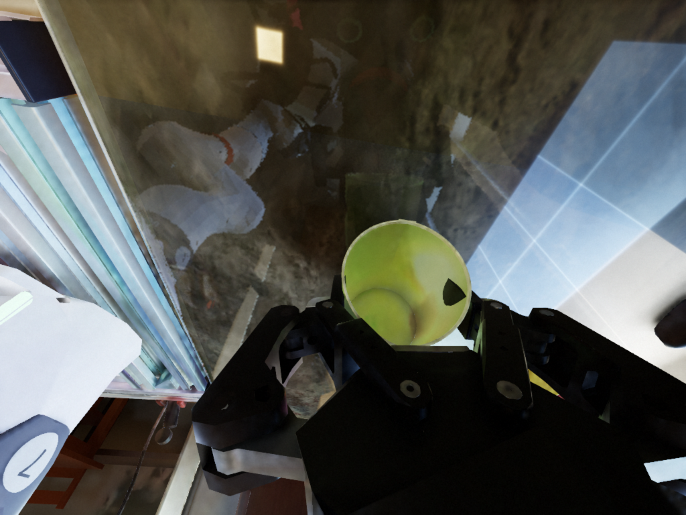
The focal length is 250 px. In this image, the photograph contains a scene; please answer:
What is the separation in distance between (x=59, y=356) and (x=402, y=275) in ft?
0.965

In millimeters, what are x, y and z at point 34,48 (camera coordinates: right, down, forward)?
(-173, -117, 143)

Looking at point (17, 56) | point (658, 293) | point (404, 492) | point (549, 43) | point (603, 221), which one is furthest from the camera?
point (658, 293)

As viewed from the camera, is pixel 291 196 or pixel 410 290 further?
pixel 410 290

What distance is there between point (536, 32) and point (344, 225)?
0.134m

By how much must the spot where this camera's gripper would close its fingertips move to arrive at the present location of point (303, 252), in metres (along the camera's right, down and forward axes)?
(-0.063, -0.022, 0.032)

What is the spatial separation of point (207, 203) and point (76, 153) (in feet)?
0.330

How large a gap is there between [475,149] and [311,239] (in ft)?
0.392

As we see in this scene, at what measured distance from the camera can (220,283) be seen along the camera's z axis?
0.743 feet

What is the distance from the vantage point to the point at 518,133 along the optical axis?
13.9 centimetres

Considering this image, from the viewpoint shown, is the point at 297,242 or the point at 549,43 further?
the point at 297,242

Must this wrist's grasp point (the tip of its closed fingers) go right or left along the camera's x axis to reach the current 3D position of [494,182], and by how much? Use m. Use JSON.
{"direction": "right", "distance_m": 0.062}

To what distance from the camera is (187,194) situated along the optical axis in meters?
0.169

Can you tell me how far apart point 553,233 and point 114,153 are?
11.47 inches

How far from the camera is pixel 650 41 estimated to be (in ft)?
0.372

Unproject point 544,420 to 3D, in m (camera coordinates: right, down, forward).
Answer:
(0.051, 0.041, 0.065)

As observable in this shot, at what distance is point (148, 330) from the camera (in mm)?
309

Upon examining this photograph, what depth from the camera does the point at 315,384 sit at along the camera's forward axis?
0.366 metres

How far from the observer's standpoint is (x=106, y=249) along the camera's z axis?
0.223m

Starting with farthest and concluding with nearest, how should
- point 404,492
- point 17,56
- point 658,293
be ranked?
point 658,293
point 17,56
point 404,492

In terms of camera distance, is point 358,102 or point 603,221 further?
point 603,221

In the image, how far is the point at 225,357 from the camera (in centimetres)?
31.7

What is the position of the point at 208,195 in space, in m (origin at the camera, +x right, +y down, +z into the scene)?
(-0.089, -0.041, 0.169)

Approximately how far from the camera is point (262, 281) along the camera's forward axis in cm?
22.4

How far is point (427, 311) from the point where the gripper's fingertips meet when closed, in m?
0.038

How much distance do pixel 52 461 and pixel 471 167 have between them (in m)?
0.394

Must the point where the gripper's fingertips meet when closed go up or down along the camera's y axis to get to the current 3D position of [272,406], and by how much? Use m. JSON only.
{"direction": "down", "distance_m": 0.021}
